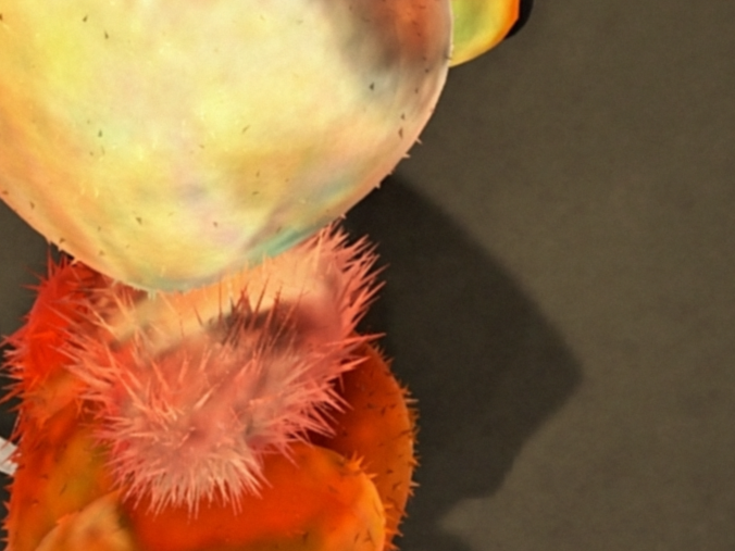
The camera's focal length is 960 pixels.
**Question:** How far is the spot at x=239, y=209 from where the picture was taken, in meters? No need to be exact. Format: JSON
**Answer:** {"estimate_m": 0.14}

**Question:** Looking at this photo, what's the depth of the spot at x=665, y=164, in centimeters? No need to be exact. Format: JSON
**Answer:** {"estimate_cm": 23}

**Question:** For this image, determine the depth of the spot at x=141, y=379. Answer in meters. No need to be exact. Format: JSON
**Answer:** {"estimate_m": 0.15}

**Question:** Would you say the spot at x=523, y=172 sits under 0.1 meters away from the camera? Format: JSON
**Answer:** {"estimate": false}

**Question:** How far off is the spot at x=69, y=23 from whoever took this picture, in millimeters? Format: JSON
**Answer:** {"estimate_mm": 128}

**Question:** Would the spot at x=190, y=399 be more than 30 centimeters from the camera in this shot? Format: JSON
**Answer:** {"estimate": false}

